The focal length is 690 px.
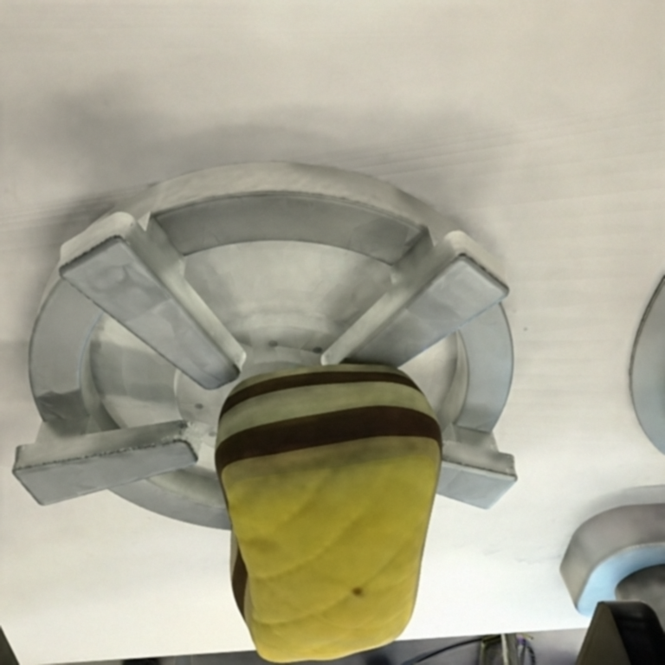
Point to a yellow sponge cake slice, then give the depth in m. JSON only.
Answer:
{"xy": [347, 525], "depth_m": 0.143}

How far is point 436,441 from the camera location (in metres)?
0.148

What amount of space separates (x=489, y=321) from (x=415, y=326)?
0.029m

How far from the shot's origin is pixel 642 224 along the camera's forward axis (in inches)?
6.84

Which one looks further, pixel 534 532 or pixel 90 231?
pixel 534 532

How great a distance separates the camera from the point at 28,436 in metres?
0.211

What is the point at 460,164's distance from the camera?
0.159 meters

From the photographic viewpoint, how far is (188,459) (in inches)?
7.26

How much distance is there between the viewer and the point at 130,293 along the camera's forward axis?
5.69 inches

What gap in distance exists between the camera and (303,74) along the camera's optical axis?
143 mm

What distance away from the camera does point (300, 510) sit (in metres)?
0.140

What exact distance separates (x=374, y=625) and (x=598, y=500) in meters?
0.126

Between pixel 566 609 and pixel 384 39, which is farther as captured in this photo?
pixel 566 609

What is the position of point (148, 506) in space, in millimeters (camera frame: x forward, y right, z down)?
(219, -58, 55)

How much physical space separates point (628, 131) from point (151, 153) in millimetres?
107

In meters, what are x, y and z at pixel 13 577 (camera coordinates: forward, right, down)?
(0.262, -0.121, 0.093)
